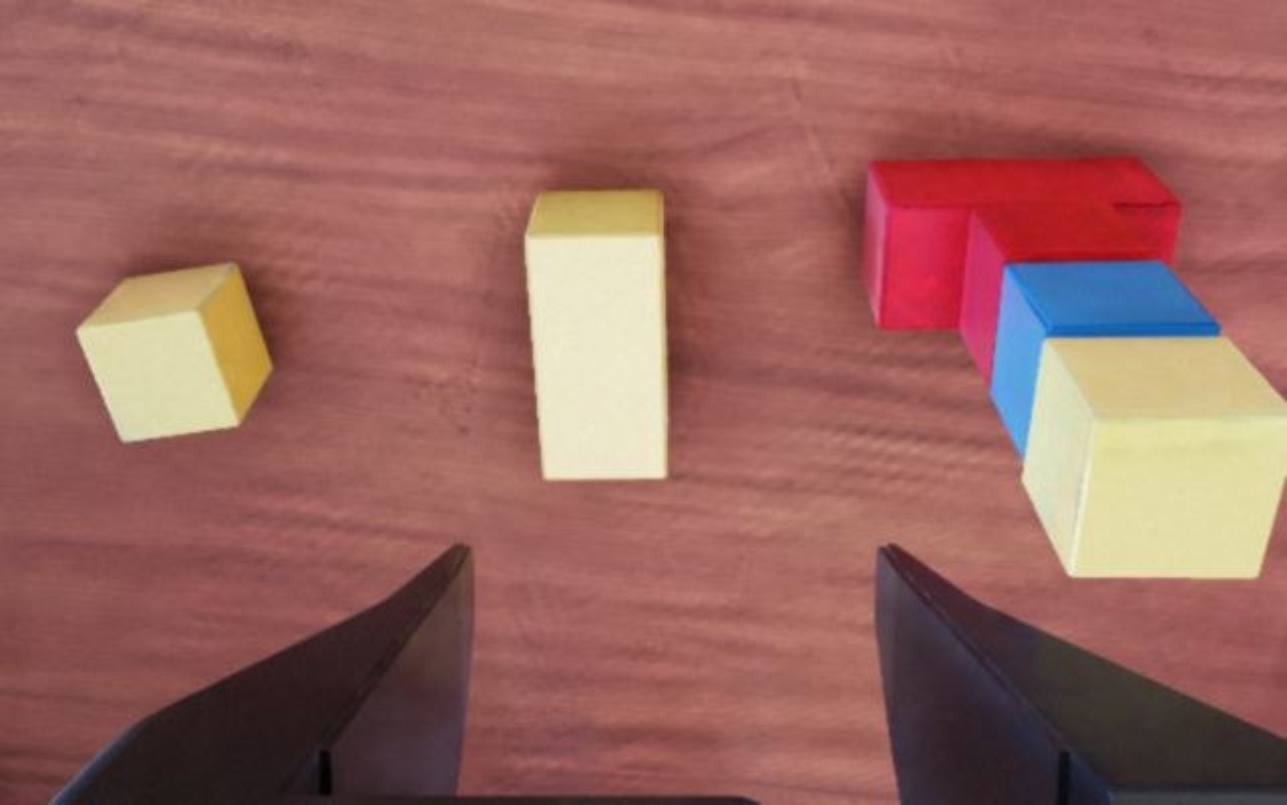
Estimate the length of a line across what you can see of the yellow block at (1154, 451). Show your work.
Actual size ≈ 4.0 cm
Opposite edges: (1154, 336), (1154, 577)
Size in pixels = 577 - 336 = 241 px
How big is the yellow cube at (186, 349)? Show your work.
Actual size ≈ 3.9 cm
Opposite edges: (96, 381), (257, 326)
Size in pixels = sqrt((257 - 96)^2 + (381 - 326)^2) = 170 px
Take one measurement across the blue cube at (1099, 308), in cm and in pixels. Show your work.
Actual size ≈ 3.7 cm
Opposite edges: (991, 379), (1166, 265)
Size in pixels = sqrt((1166 - 991)^2 + (379 - 265)^2) = 209 px
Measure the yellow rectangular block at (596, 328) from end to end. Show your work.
Actual size ≈ 6.6 cm
Opposite edges: (593, 191), (600, 478)
Size in pixels = sqrt((600 - 593)^2 + (478 - 191)^2) = 287 px
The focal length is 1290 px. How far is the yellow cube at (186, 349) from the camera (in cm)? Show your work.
Distance = focal length * actual size / size in pixels = 1290 * 3.9 / 170 = 29.6 cm
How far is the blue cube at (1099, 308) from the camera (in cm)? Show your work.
Distance = focal length * actual size / size in pixels = 1290 * 3.7 / 209 = 22.8 cm
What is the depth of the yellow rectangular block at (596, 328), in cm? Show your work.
Distance = focal length * actual size / size in pixels = 1290 * 6.6 / 287 = 29.7 cm
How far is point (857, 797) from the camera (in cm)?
38.6
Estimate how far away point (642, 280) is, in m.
0.277
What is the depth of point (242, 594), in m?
0.355
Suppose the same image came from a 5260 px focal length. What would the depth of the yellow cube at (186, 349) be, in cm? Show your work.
Distance = focal length * actual size / size in pixels = 5260 * 3.9 / 170 = 120.7 cm
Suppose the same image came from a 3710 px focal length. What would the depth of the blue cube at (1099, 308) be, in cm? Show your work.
Distance = focal length * actual size / size in pixels = 3710 * 3.7 / 209 = 65.7 cm
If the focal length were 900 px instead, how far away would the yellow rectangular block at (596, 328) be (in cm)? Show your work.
Distance = focal length * actual size / size in pixels = 900 * 6.6 / 287 = 20.7 cm
